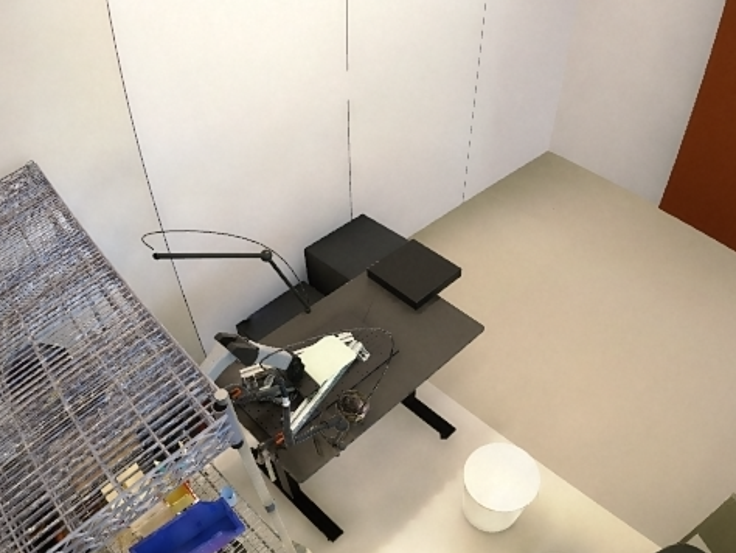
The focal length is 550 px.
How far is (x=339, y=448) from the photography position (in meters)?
1.80

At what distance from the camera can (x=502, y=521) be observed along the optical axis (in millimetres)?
2161

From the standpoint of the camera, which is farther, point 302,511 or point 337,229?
point 337,229

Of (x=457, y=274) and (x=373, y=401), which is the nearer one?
(x=373, y=401)

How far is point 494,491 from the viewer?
6.931ft

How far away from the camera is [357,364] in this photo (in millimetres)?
2105

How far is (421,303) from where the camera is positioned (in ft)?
7.54

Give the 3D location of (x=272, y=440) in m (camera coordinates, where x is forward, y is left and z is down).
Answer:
(1.830, 0.337, 0.556)

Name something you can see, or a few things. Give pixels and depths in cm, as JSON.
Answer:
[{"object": "white bucket", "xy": [486, 479], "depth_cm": 215.7}, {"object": "blue container", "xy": [163, 552], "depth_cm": 156.3}]

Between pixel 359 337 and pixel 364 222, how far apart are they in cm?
122.2

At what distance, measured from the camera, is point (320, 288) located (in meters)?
3.23

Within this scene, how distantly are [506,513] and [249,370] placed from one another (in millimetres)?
1190

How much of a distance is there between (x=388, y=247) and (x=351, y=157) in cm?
54.8

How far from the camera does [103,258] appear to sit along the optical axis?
1283 mm

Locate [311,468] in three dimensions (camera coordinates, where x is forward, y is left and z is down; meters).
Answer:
(1.785, 0.202, 0.641)

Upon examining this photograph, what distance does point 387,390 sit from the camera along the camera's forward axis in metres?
2.02

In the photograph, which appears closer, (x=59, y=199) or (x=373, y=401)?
(x=59, y=199)

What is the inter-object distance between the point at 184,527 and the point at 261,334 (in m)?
1.46
